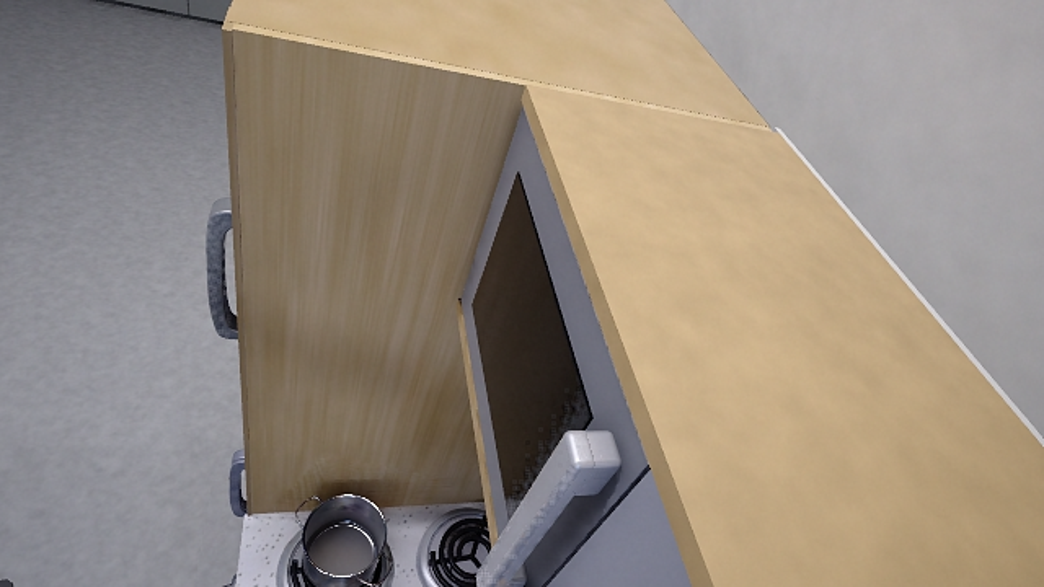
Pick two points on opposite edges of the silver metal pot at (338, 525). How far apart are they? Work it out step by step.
Physical size ≈ 10.3 cm
Edges: (303, 547), (386, 535)
Apparent size = sqrt((386 - 303)^2 + (547 - 535)^2) = 84 px
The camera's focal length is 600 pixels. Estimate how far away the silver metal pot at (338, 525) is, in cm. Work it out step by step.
Depth = focal length * physical size / apparent size = 600 * 10.3 / 84 = 73.6 cm
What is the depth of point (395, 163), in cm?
41.7
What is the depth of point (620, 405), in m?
0.25
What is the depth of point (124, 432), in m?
1.37
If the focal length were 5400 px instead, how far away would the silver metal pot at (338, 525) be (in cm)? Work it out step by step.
Depth = focal length * physical size / apparent size = 5400 * 10.3 / 84 = 662.1 cm
